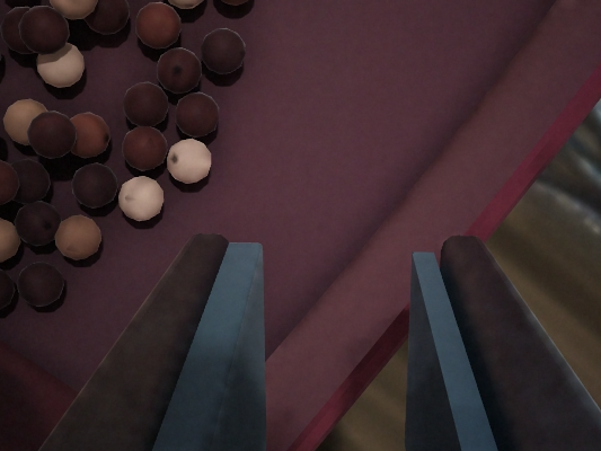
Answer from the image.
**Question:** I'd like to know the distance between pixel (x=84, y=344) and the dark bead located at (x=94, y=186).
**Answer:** 0.031 m

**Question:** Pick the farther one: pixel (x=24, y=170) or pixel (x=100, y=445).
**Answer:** pixel (x=24, y=170)

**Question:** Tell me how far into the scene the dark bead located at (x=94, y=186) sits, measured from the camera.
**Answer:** 0.143 m

